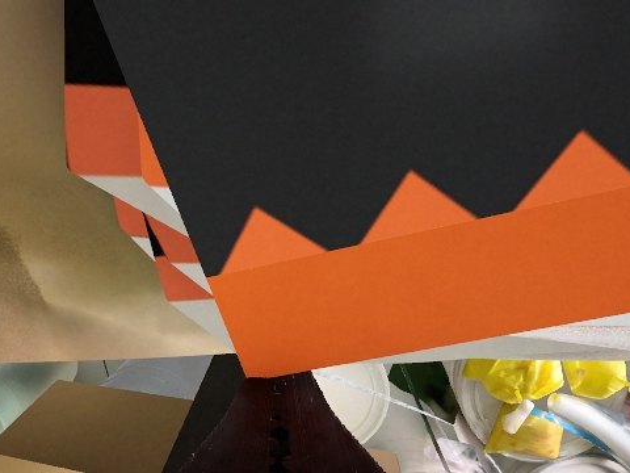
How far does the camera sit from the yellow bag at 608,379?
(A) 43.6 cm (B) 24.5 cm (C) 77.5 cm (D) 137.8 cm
(C)
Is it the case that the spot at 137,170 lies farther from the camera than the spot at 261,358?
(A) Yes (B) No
(A)
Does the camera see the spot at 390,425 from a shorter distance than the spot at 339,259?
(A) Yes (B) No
(B)
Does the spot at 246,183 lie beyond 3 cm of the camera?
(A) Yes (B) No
(A)
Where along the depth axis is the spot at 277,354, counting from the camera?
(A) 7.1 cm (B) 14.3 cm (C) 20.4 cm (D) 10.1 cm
(A)
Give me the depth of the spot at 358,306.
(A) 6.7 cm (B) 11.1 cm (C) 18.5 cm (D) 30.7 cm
(A)
